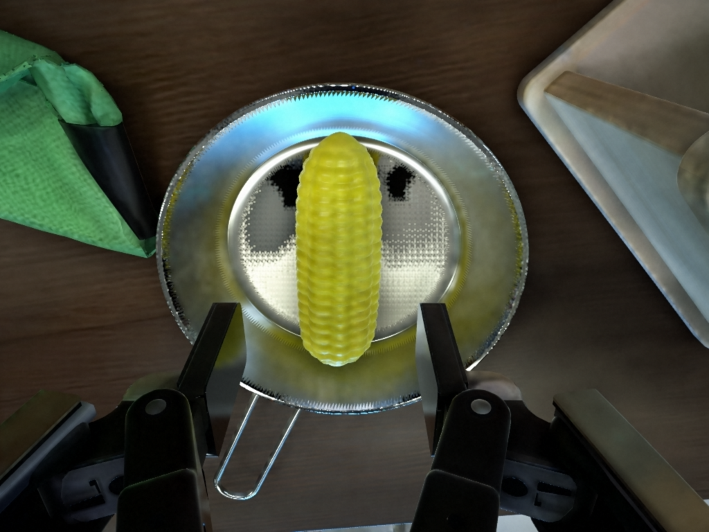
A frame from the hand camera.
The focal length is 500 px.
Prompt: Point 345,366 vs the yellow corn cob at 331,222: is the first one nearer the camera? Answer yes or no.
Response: no

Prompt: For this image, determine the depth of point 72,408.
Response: 3.7 inches

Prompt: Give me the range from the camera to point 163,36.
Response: 6.7 inches

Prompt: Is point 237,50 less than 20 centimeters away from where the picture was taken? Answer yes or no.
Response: yes

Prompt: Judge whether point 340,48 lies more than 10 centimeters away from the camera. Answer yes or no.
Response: yes

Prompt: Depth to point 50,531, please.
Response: 4.0 inches

